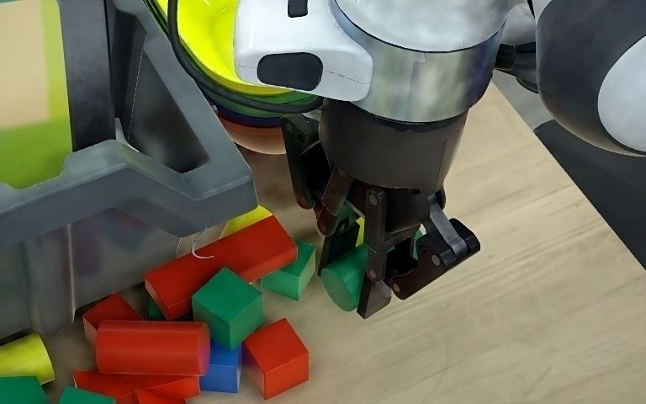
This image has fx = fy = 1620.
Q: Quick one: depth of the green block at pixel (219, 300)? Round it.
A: about 92 cm
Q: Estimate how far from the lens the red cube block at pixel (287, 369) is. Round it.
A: about 94 cm
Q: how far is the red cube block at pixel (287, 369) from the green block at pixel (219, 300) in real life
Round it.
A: about 6 cm
